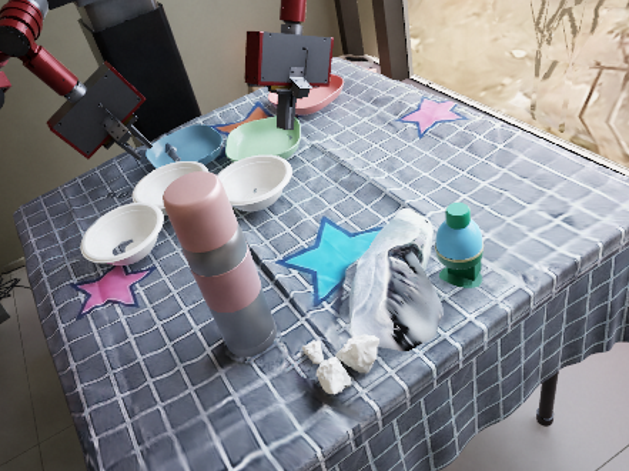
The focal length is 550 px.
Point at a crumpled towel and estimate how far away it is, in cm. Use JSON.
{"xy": [391, 293], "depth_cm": 66.7}
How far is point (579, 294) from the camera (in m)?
0.727
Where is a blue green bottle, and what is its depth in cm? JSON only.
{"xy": [461, 260], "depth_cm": 64.6}
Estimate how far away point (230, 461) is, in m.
0.580
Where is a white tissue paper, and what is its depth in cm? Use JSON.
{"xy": [361, 346], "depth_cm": 60.8}
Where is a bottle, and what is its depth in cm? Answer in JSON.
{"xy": [254, 326], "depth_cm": 65.8}
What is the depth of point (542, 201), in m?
0.777
